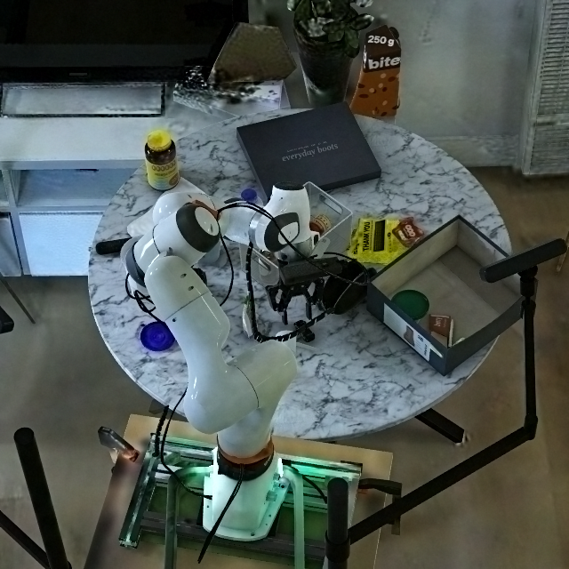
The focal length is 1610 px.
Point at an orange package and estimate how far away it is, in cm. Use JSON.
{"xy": [379, 69], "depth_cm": 428.9}
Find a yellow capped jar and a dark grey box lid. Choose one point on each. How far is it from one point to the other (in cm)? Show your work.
Yellow capped jar: at (157, 168), depth ~ 406.4 cm
Dark grey box lid: at (332, 136), depth ~ 420.4 cm
Gap across the image ~ 45.7 cm
Depth gap = 420.4 - 406.4 = 14.0 cm
Straight-line distance = sqrt(gap across the image**2 + depth gap**2) = sqrt(45.7**2 + 14.0**2) = 47.8 cm
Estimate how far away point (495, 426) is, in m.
4.533
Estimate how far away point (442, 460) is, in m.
4.465
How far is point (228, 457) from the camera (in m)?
3.322
